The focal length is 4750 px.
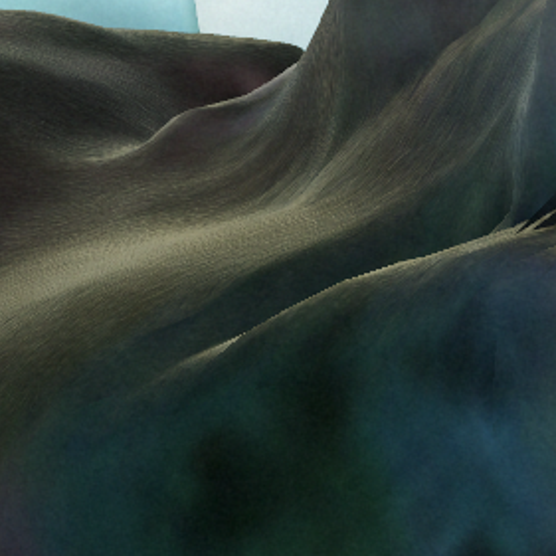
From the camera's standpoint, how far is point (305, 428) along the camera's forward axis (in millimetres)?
614

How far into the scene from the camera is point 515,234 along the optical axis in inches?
23.77

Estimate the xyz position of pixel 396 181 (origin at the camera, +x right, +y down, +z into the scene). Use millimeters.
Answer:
(17, -14, 668)

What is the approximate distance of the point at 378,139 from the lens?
69.6cm

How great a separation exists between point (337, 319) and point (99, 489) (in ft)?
0.17

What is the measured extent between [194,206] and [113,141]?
0.08 m

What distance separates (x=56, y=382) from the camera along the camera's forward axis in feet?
2.20

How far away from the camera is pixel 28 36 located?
3.035 ft

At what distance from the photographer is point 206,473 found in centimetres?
62.9

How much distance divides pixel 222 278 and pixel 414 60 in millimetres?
65

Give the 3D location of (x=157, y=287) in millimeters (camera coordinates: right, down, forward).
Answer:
(-17, 1, 674)

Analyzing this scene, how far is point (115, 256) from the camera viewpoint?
74.1cm

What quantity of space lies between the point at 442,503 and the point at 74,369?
9.0 centimetres

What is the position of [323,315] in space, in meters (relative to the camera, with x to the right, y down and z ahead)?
(0.006, 0.005, 0.619)

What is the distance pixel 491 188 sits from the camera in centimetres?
62.7

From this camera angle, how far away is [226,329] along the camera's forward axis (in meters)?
0.65

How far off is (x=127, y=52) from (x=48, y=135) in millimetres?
77
